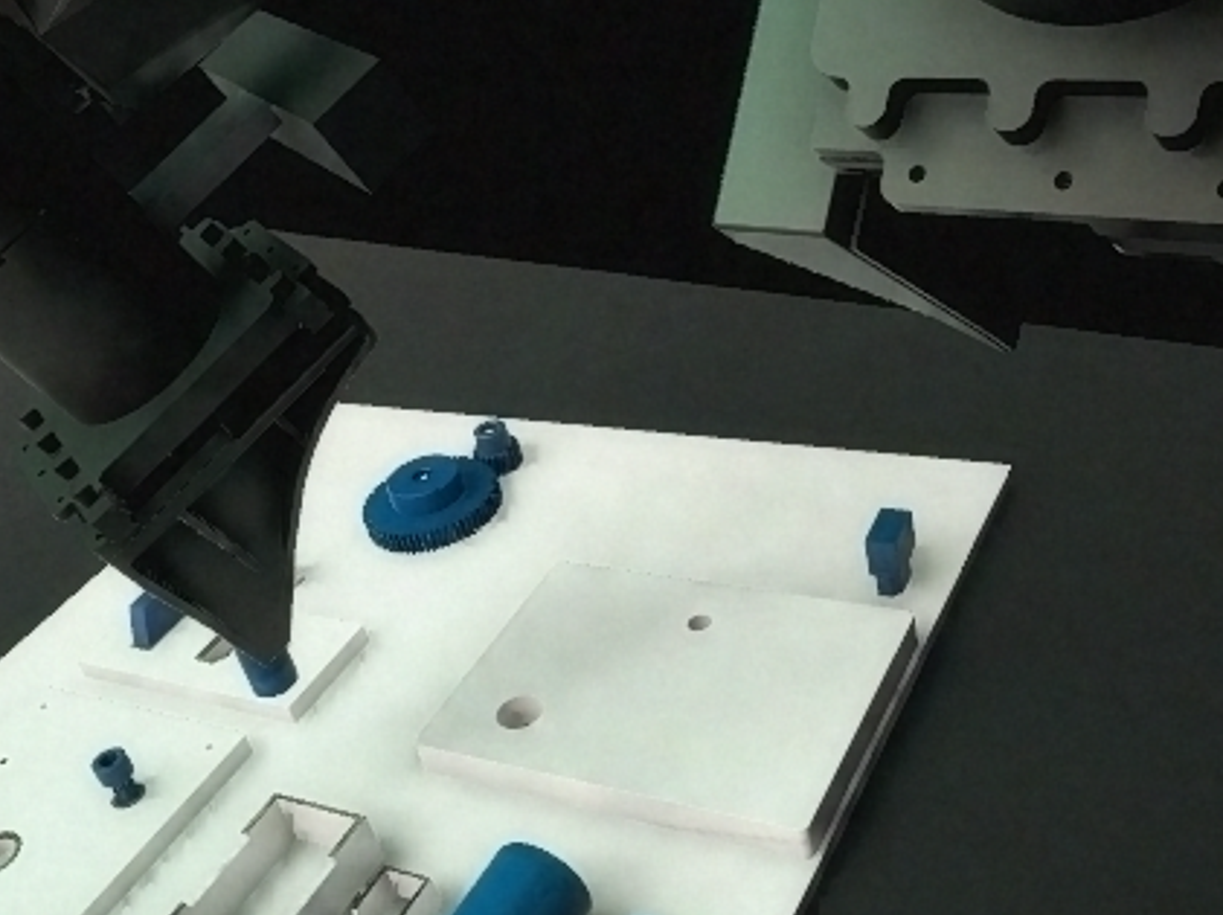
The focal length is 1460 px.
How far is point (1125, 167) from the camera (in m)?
0.18
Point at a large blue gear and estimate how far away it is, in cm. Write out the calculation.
Location: (463, 489)
Endpoints: (365, 525), (499, 480)
Size in pixels = √((499 - 365)² + (525 - 480)²) = 141 px
Physical size ≈ 6.2 cm
Depth = focal length · physical size / size in pixels = 1460 · 6.2 / 141 = 64.2 cm
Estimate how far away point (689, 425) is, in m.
0.69
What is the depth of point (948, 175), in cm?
19.2
